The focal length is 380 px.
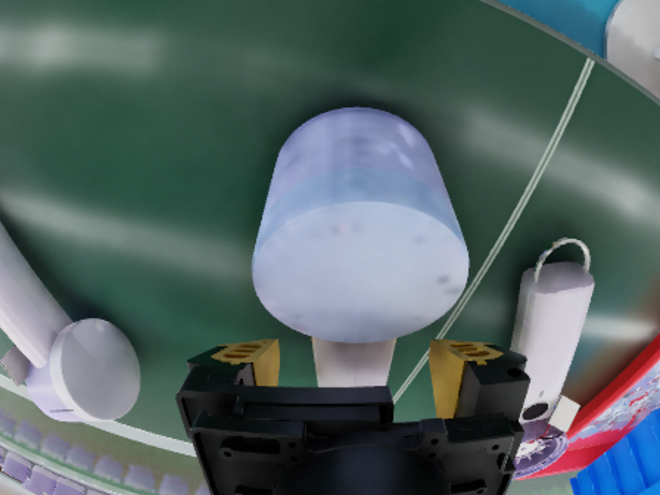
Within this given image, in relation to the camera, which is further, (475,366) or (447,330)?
(447,330)

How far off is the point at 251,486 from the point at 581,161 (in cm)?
18.6

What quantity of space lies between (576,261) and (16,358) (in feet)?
1.097

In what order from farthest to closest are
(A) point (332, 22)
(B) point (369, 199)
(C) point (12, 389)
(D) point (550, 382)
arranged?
(C) point (12, 389) → (D) point (550, 382) → (A) point (332, 22) → (B) point (369, 199)

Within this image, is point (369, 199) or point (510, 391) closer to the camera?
point (369, 199)

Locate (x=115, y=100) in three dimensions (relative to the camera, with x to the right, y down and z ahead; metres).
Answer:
(-0.089, -0.059, 0.129)

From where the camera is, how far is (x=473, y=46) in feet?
0.376

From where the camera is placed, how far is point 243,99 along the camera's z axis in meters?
0.130

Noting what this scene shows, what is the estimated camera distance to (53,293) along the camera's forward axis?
0.660 feet

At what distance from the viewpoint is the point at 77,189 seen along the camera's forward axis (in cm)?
15.4

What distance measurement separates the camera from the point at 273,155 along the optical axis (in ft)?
0.474

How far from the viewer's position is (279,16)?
0.112 metres

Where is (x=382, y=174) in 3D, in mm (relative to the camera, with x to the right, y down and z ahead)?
(13, -18, 93)

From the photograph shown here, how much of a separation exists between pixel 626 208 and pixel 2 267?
13.34 inches

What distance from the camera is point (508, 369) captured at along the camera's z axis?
0.406 ft

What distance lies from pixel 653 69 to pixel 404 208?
112.1 centimetres

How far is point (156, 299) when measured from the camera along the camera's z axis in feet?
0.647
